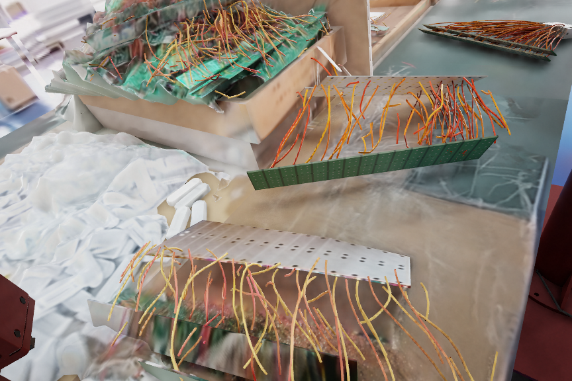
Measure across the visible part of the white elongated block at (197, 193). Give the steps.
Physical size ≈ 4.7 cm
Endpoints: (182, 206), (208, 185)
Size in pixels = sqrt((208 - 182)^2 + (206 - 185)^2) = 33 px
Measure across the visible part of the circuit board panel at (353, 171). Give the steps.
Physical size ≈ 27.0 cm
Endpoints: (252, 186), (483, 153)
Size in pixels = sqrt((483 - 252)^2 + (186 - 153)^2) = 233 px
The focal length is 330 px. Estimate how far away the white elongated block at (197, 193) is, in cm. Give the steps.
Depth = focal length * physical size / size in pixels = 330 * 4.7 / 33 = 47.0 cm
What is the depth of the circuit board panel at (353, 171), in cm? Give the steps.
Depth = focal length * physical size / size in pixels = 330 * 27.0 / 233 = 38.2 cm
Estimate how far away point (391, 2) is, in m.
0.881
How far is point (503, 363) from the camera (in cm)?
23.8
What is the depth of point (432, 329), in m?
0.266
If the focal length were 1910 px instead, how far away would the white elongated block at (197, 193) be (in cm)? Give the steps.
Depth = focal length * physical size / size in pixels = 1910 * 4.7 / 33 = 272.0 cm
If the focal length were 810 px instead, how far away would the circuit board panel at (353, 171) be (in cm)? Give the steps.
Depth = focal length * physical size / size in pixels = 810 * 27.0 / 233 = 93.9 cm
